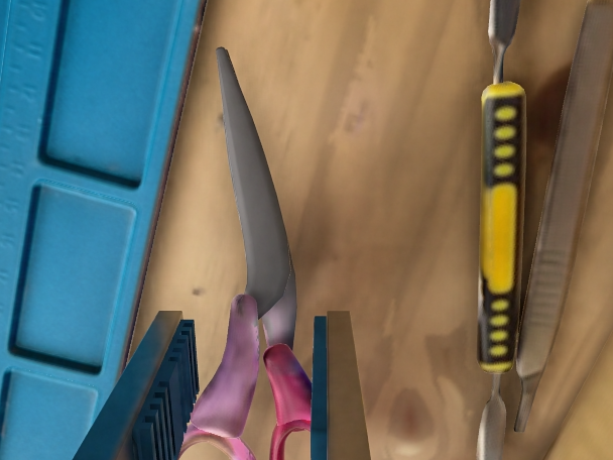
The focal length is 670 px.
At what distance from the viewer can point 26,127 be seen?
6.65 inches

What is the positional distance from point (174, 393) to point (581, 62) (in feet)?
0.402

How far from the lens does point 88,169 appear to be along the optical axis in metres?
0.174

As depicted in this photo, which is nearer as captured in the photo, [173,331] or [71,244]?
[173,331]

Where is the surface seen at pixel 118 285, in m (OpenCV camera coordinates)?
(-0.052, 0.015, 0.185)

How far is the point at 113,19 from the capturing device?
16.2 cm

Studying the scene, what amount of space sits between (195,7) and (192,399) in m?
0.093

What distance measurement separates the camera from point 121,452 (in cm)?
11.6

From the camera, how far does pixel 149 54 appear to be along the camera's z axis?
16.4 centimetres

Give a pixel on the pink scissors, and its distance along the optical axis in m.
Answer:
(230,406), 0.166 m

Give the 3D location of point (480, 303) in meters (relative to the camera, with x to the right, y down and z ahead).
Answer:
(0.047, 0.020, 0.180)

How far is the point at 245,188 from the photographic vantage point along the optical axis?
0.497 ft

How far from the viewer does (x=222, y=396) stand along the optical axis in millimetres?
165

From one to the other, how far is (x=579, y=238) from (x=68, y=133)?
13.6 cm

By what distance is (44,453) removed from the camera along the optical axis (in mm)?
204

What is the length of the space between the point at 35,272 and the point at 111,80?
0.189ft

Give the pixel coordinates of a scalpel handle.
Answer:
[548,297]

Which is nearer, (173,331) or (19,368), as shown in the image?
(173,331)
